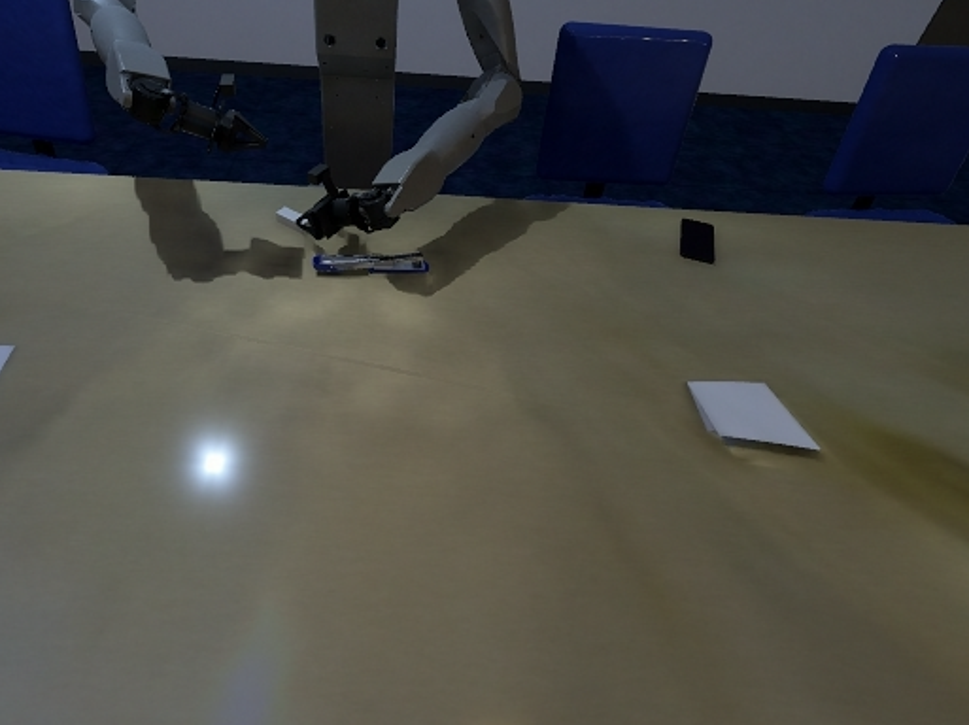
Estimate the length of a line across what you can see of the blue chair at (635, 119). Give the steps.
Physical size ≈ 44.0 cm
Endpoints: (548, 101), (685, 130)
Size in pixels = √((685 − 548)² + (130 − 101)²) = 140 px
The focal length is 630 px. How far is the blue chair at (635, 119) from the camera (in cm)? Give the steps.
Depth = focal length × physical size ÷ size in pixels = 630 × 44.0 ÷ 140 = 198.0 cm
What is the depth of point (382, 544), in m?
0.872
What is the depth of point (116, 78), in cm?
114.9
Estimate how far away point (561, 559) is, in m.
0.875
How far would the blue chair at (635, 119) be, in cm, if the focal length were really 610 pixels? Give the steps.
Depth = focal length × physical size ÷ size in pixels = 610 × 44.0 ÷ 140 = 191.7 cm
